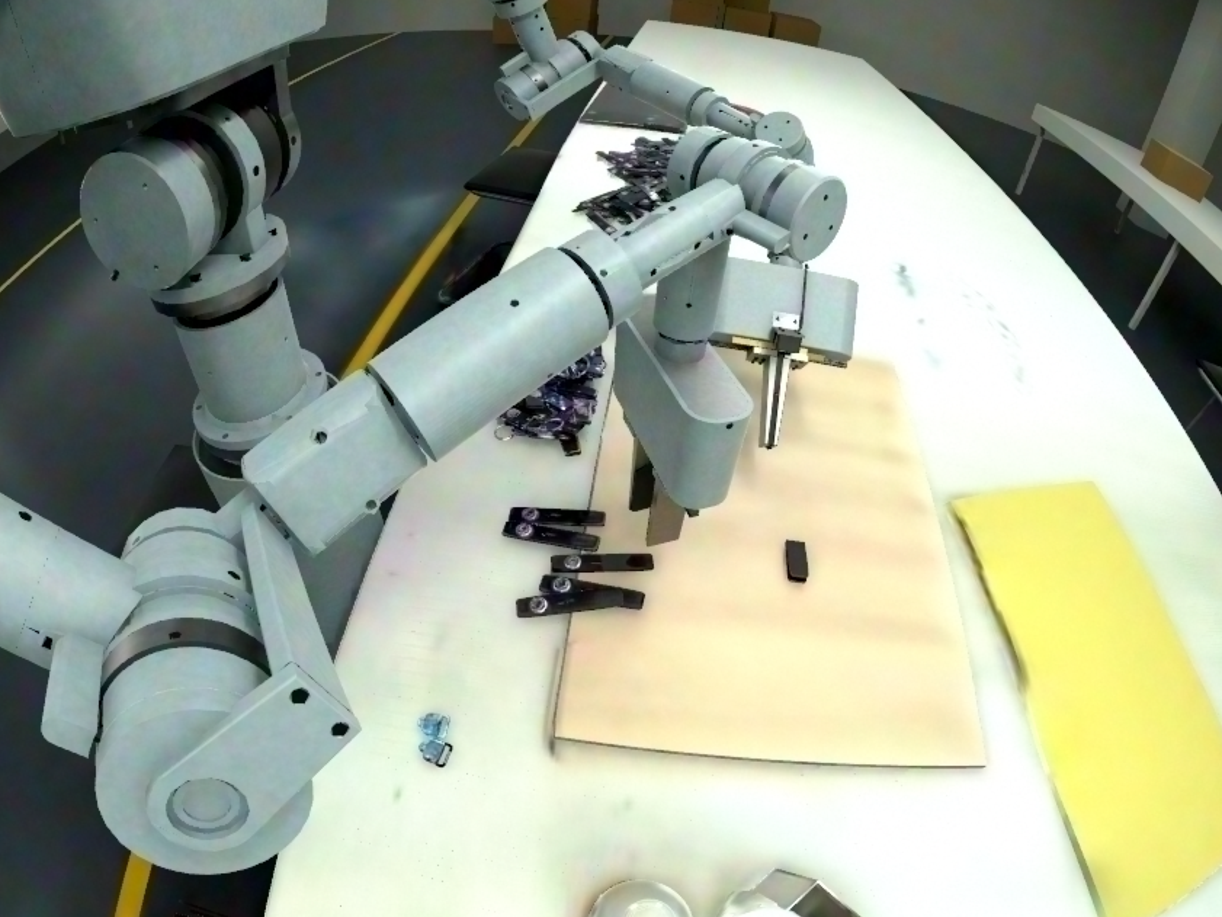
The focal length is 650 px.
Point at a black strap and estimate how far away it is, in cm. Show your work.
Location: (597, 600)
Edges: (515, 608), (623, 595)
Apparent span = √((623 - 515)² + (608 - 595)²) = 109 px
Physical span ≈ 9.4 cm
Depth = focal length × physical span / apparent span = 650 × 9.4 / 109 = 56.1 cm
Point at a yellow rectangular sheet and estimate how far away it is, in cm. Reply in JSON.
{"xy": [1113, 720], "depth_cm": 51.5}
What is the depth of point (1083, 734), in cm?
51.0
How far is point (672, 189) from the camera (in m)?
0.345
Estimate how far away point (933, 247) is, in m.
1.189
